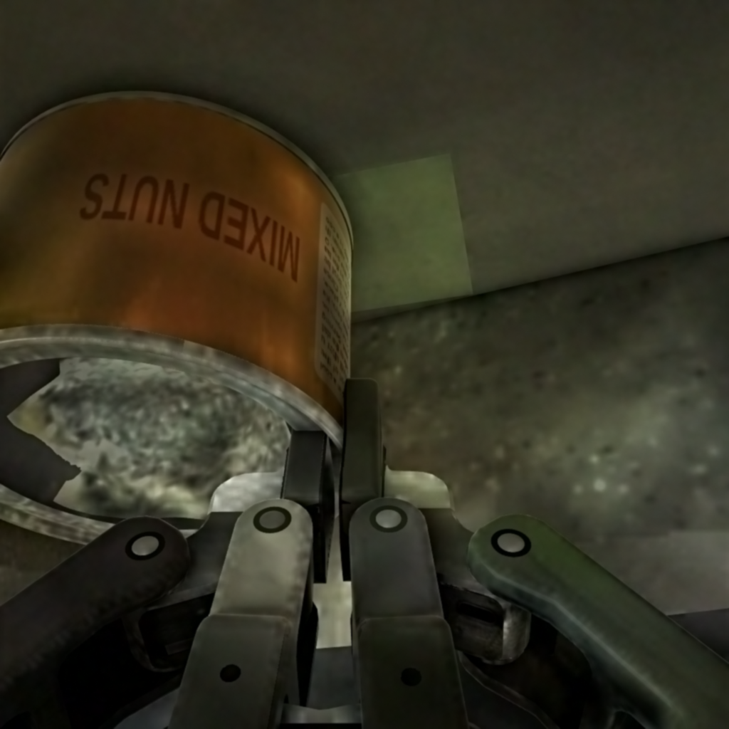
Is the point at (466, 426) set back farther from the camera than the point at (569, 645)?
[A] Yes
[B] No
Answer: A
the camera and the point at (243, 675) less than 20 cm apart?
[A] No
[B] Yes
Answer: B
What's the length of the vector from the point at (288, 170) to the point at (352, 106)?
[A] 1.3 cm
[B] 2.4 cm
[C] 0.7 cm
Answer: B
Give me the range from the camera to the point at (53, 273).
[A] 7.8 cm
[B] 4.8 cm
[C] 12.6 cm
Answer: C
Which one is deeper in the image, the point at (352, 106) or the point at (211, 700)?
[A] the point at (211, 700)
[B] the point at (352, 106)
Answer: B
